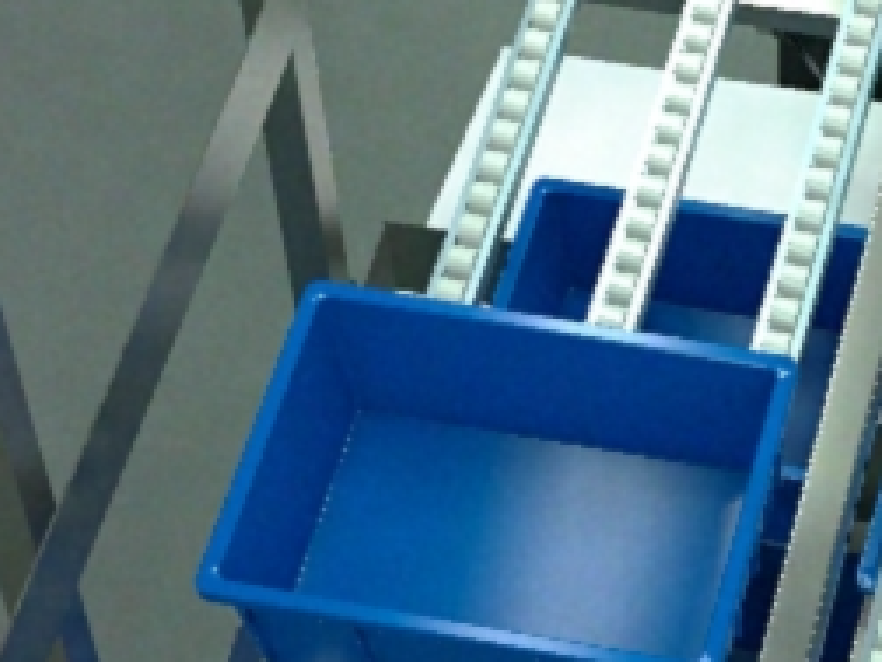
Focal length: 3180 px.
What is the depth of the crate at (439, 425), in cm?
244.1
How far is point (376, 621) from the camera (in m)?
2.334
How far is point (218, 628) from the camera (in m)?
3.978
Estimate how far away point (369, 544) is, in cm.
254.2
